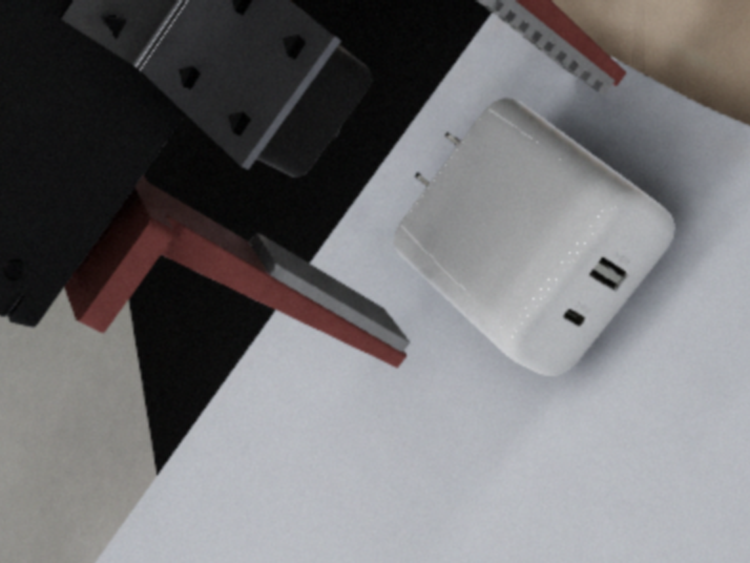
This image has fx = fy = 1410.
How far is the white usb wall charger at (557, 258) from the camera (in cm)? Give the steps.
True size ≈ 5.4 cm
Opposite edges: (441, 168), (620, 308)
Apparent size = √((620 - 441)² + (308 - 168)²) = 227 px
Distance = focal length × true size / apparent size = 1410 × 5.4 / 227 = 33.5 cm
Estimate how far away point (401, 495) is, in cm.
35.5
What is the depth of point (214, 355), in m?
0.881
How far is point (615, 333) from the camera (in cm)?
33.0
